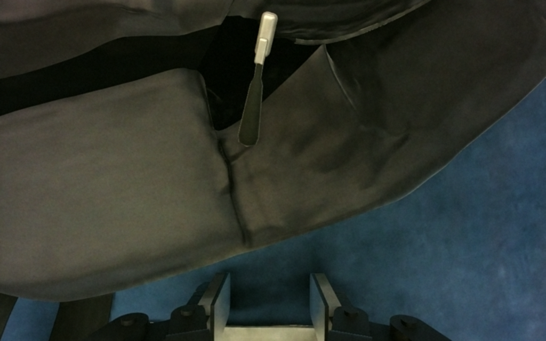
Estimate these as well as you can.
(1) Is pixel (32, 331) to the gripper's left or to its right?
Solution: left
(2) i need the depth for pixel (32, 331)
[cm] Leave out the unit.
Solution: 14.6
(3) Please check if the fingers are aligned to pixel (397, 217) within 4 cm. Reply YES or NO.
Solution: NO
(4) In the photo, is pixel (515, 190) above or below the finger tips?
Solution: above
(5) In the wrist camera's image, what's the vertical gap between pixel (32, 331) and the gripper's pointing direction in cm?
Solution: down by 2.1
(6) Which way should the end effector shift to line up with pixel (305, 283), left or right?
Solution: right
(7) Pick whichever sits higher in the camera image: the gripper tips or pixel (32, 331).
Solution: the gripper tips
